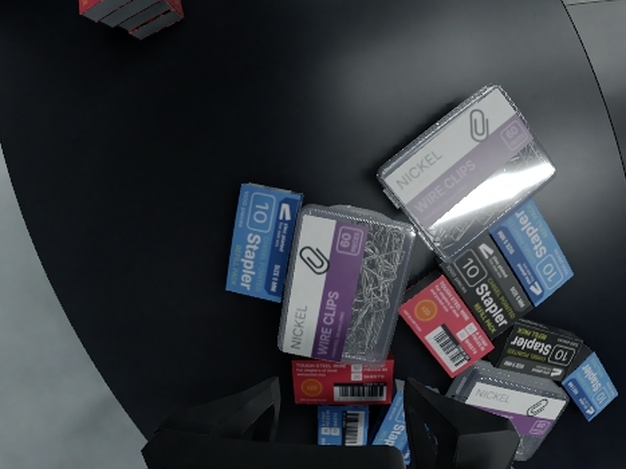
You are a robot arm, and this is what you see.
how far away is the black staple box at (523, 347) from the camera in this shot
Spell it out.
six inches
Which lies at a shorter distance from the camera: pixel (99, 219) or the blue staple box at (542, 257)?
the blue staple box at (542, 257)
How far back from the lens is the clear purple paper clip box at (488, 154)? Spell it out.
five inches
